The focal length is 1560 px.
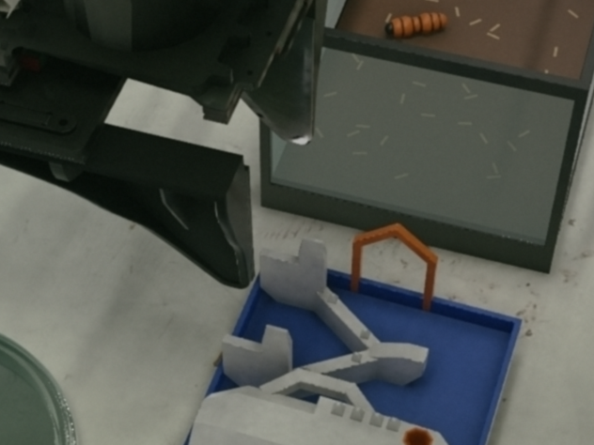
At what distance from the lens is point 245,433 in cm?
61.8

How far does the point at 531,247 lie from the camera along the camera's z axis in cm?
73.1

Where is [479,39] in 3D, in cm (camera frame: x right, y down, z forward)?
(9.6, -9.6, 82.2)

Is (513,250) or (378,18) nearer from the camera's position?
(513,250)

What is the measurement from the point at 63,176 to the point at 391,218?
0.235 metres

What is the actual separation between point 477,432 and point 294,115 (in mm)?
159

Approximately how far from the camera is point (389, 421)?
2.027 ft

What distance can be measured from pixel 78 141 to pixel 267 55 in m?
0.072

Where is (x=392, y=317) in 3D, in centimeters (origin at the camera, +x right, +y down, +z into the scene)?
(4.3, 4.3, 70.6)

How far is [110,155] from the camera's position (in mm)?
538

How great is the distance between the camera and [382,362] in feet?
2.211

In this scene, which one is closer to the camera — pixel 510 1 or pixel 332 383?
pixel 332 383

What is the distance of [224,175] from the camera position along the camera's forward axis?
53.3 cm

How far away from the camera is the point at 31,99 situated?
0.549 m

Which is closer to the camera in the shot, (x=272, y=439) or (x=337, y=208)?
(x=272, y=439)

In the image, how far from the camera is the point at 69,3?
1.763 ft

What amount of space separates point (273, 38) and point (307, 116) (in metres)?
0.087
